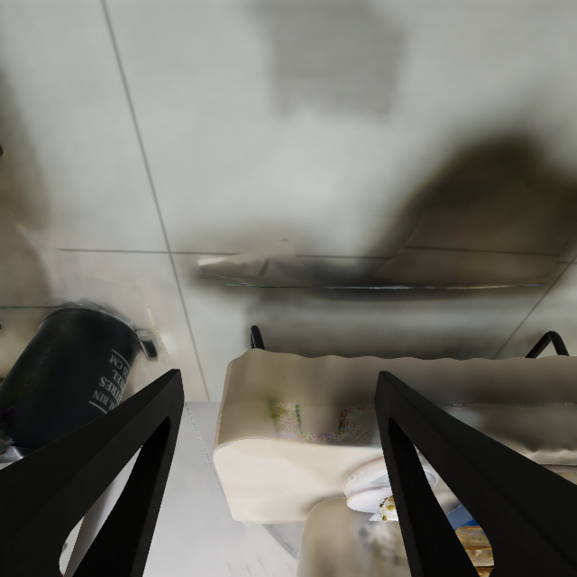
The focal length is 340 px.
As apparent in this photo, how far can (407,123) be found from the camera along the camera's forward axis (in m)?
0.377

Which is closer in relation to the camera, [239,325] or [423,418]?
[423,418]

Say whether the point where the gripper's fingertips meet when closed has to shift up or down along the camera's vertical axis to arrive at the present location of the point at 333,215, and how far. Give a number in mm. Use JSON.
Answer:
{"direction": "up", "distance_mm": 130}

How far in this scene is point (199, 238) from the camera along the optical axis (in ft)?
1.593

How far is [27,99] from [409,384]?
543 mm

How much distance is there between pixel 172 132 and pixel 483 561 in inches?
26.82

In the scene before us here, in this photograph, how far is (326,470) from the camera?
45.1 centimetres

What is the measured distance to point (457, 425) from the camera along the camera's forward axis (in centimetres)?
7.6

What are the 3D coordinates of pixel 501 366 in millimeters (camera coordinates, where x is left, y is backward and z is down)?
(-294, -476, 108)

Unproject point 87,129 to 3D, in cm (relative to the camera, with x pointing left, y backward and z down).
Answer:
(22.2, -38.0, -17.5)

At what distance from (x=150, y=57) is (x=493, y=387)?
0.543m

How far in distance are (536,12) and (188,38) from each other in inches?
12.48

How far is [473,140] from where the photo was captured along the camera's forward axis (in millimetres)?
390

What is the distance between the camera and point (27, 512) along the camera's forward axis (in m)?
0.049

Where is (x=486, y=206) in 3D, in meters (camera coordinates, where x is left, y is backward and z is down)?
(-0.259, -0.451, -0.107)

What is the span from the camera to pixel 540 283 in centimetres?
55.1

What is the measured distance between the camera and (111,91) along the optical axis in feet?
1.160

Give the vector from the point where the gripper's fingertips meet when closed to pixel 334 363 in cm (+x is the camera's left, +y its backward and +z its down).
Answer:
(-6.4, -34.9, 6.9)

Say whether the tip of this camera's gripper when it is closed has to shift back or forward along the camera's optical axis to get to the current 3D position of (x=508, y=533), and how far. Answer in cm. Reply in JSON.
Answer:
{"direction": "back", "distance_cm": 6.3}

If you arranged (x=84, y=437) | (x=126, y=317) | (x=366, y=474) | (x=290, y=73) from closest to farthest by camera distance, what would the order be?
(x=84, y=437) < (x=290, y=73) < (x=366, y=474) < (x=126, y=317)

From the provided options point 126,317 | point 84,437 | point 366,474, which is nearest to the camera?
point 84,437

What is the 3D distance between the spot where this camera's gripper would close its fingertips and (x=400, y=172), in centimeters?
37.3

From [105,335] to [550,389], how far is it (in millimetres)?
656

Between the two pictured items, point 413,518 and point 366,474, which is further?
point 366,474

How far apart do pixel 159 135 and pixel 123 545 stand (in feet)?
1.297

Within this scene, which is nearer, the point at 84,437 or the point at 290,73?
the point at 84,437

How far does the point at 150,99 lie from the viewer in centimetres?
35.9
